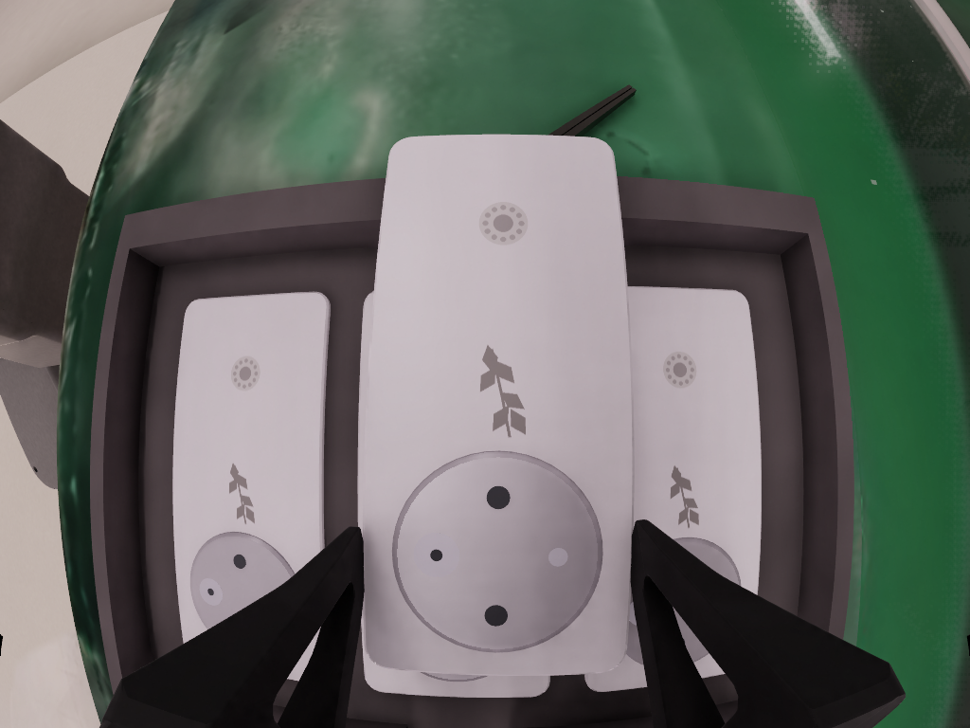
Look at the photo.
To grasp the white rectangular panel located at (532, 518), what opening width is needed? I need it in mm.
Maybe 71 millimetres.
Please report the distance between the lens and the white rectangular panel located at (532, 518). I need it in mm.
Close to 117 millimetres.
